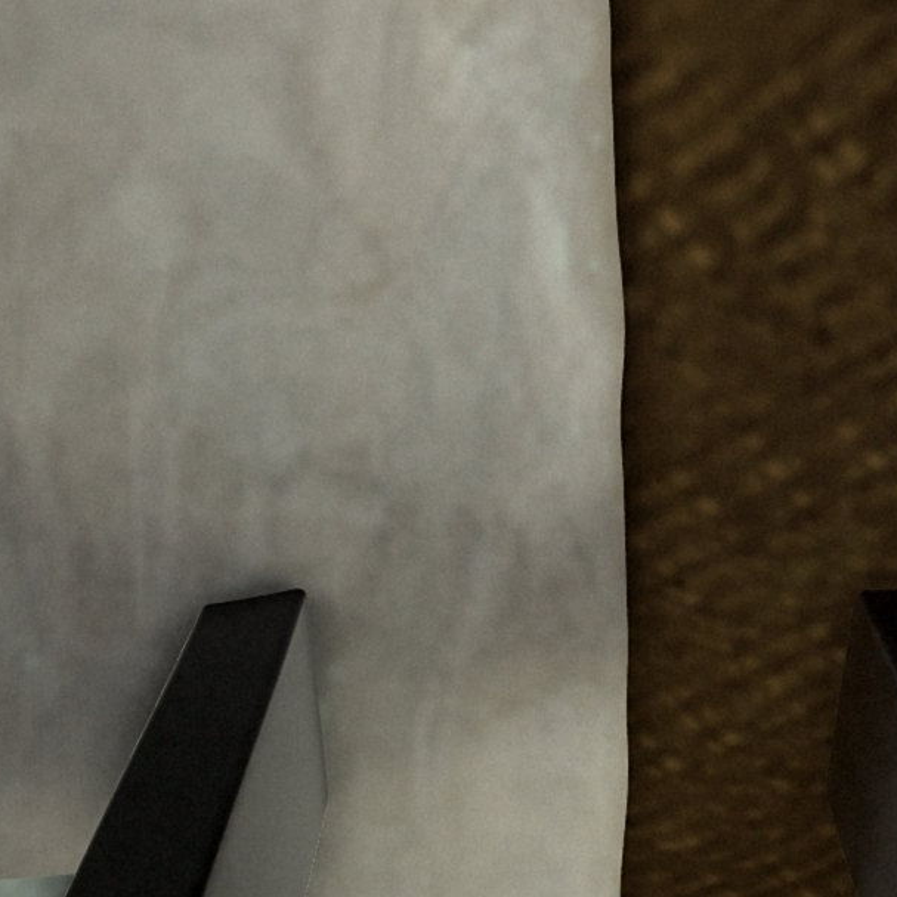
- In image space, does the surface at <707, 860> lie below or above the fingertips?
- Below.
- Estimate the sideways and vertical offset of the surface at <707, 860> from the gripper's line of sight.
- 1.5cm right, 3.6cm down.
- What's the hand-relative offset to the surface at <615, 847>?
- 0.4cm right, 2.6cm down, 0.6cm forward.
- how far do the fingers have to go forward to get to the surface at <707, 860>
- 1.4cm.
